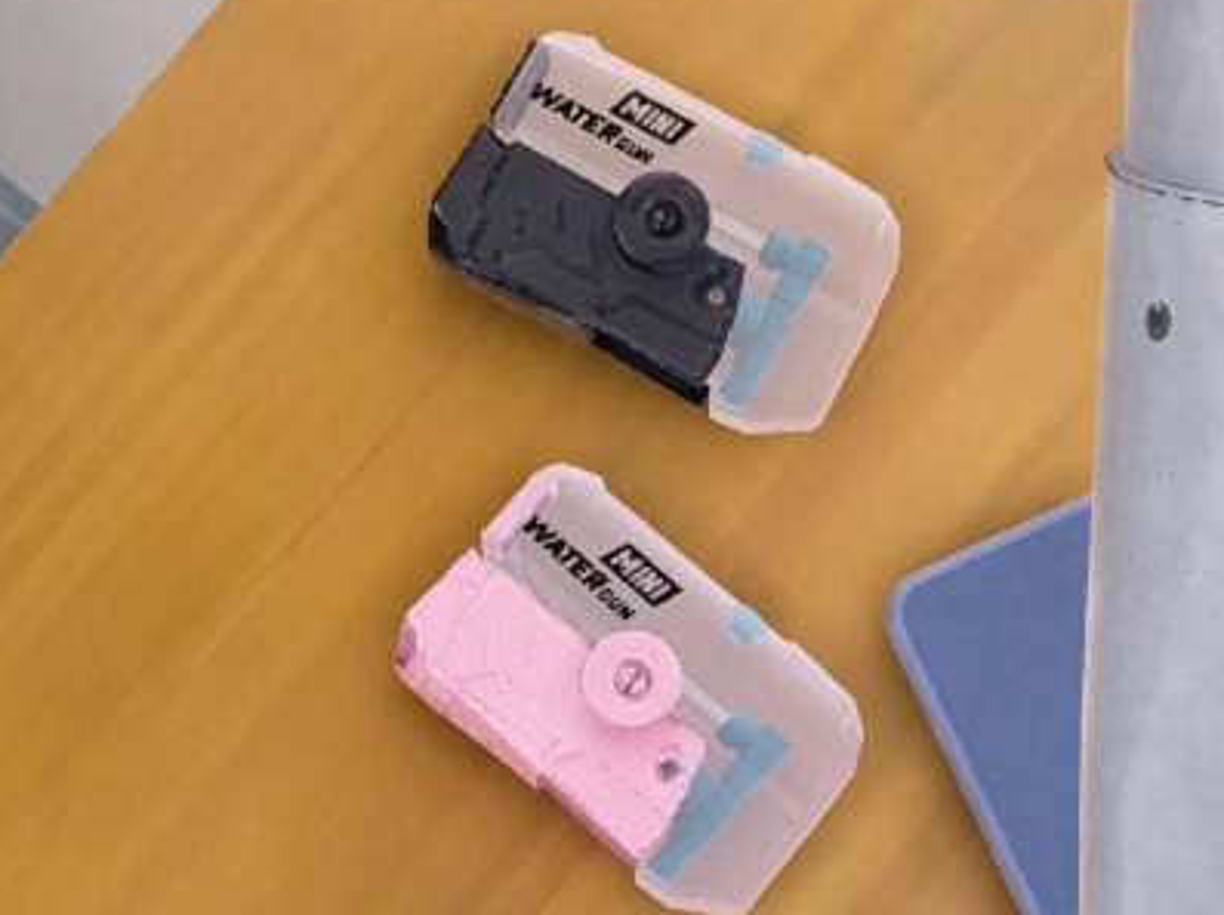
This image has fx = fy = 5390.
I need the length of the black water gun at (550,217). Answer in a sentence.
I'd guess 0.095 meters.

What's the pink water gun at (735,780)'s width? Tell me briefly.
Roughly 0.057 meters.

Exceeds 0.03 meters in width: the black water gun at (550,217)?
yes

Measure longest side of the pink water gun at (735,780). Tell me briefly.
Roughly 0.093 meters.

